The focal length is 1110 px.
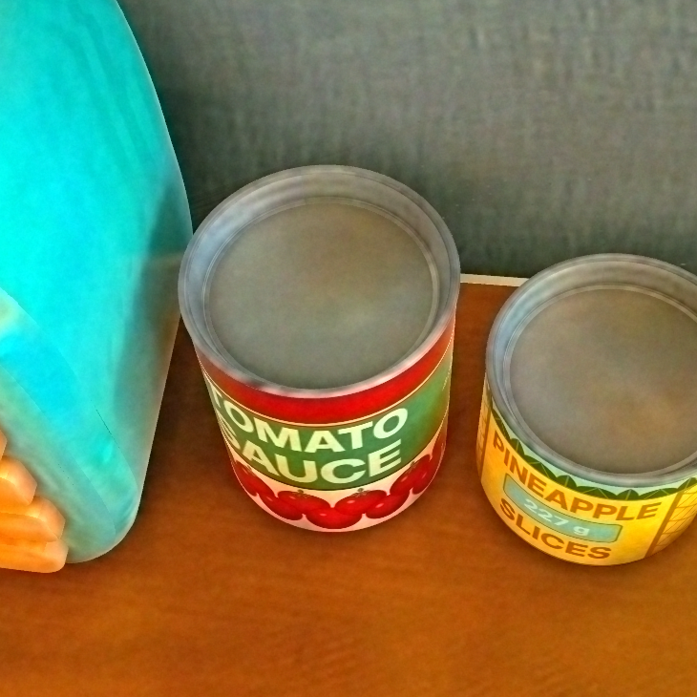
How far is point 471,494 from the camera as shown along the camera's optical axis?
0.324 meters

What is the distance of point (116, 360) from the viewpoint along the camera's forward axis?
0.841ft

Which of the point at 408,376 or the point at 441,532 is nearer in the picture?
the point at 408,376

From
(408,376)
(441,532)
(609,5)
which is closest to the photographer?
(408,376)

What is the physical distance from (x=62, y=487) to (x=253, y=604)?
78 mm

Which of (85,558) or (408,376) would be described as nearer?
(408,376)

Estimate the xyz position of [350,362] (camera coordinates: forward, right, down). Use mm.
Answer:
(260, 1, 3)

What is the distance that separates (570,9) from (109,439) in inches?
6.10

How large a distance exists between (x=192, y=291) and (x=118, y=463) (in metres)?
0.044

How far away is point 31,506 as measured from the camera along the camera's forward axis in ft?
0.857

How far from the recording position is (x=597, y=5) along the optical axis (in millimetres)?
277

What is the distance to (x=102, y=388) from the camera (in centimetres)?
24.7

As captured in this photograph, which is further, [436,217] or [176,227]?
[176,227]

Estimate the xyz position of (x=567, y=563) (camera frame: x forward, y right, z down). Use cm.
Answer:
(31.2, 6.1, 6.0)

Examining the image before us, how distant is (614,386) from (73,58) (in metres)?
0.152

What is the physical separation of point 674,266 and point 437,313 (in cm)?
7.1

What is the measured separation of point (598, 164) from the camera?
327 millimetres

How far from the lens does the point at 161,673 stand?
301mm

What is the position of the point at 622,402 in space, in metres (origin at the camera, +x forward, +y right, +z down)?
(0.281, 0.069, 0.014)

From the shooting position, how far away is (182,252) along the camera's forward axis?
12.19 inches

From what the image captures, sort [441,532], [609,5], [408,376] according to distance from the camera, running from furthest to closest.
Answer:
[441,532]
[609,5]
[408,376]

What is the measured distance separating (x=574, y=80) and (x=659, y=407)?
0.298 feet

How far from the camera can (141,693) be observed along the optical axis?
29.8cm
